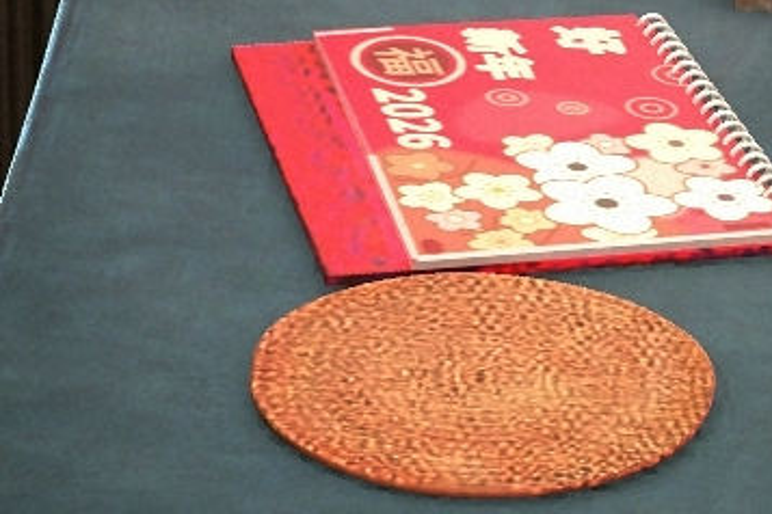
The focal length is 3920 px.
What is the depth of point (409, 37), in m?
1.571
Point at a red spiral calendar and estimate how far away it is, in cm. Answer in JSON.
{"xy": [420, 126], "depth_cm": 149.1}
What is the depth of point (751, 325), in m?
1.368
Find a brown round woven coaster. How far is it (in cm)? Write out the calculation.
Position in the image: (511, 396)
Opposite edges: (249, 385), (715, 385)
Apparent size = 715 - 249 = 466 px
True size ≈ 15.6 cm
Distance = focal length · true size / apparent size = 3920 · 15.6 / 466 = 131.2 cm
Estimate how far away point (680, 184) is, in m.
1.452
